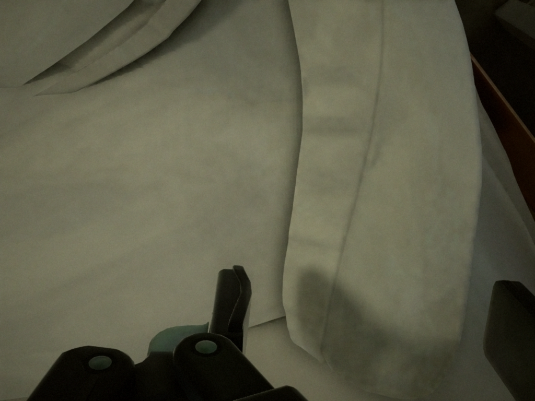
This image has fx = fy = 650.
Q1. What is the up/down distance the TCP must travel in the tool frame to align with the spot at (14, 322)?
(A) up 2.7cm (B) down 2.7cm
A1. B

Q2. Check: the spot at (428, 228) lies to the left of the end effector?
(A) Yes (B) No
A2. B

Q3. how much distance between gripper fingers and the spot at (178, 264)
(A) 4.1cm (B) 2.6cm (C) 6.4cm (D) 1.7cm
A3. C

Q4. Side offset from my fingertips to the spot at (14, 322)?
(A) right 10.9cm (B) left 10.9cm
A4. B

